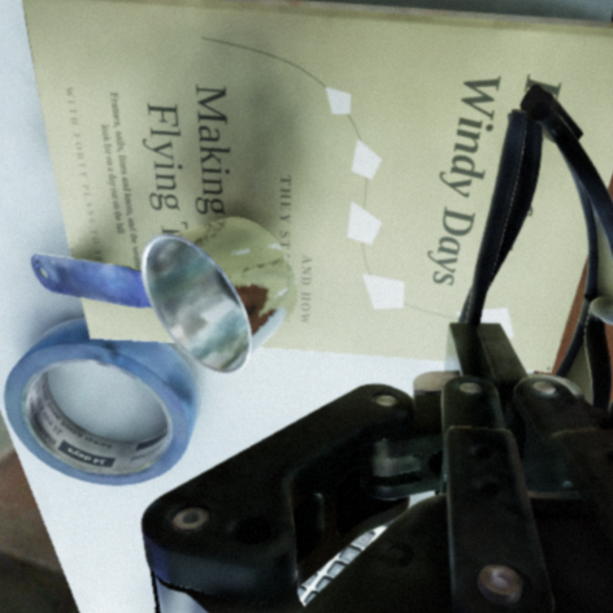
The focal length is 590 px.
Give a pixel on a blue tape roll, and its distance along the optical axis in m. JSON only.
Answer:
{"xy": [26, 390], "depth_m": 0.302}

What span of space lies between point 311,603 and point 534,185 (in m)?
0.113

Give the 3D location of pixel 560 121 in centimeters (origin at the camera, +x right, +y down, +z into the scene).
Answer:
(6.0, -4.4, 13.7)

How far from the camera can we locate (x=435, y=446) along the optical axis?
0.118m

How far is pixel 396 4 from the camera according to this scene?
22.5 centimetres

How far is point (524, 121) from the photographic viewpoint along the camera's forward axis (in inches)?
5.22

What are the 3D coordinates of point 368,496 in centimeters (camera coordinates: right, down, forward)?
(1.3, 4.1, 12.3)

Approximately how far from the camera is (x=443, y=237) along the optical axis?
23.1 centimetres

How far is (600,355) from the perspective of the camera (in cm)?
17.0

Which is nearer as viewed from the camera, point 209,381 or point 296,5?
point 296,5

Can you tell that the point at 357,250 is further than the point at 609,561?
Yes

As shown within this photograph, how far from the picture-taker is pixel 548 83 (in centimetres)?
19.9

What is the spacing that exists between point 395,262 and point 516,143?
0.107m

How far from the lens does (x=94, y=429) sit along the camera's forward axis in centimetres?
34.5

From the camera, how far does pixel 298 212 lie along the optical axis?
233 millimetres

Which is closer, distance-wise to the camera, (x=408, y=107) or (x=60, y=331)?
(x=408, y=107)

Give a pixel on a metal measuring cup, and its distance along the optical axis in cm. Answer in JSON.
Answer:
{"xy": [216, 277], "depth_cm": 24.9}

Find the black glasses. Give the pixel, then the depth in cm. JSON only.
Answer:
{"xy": [518, 161], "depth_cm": 13.7}

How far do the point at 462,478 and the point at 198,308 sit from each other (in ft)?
0.565

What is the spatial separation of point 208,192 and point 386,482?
0.487 ft
